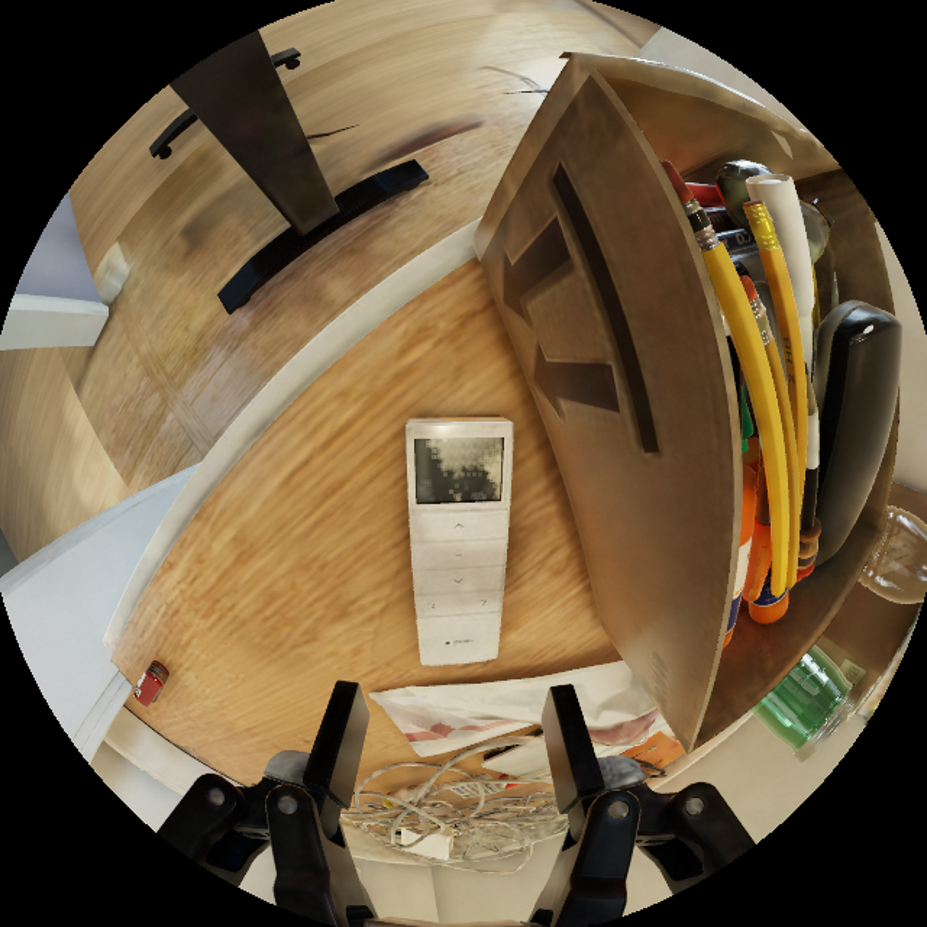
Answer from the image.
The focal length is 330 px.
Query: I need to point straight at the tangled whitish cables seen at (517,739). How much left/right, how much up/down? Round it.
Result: Right by 5 cm / down by 17 cm.
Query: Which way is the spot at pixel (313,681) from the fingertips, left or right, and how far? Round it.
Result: Left by 10 cm.
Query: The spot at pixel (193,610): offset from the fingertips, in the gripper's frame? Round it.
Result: Left by 17 cm / down by 3 cm / forward by 5 cm.
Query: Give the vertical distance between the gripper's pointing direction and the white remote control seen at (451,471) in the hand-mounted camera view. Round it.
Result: Up by 6 cm.
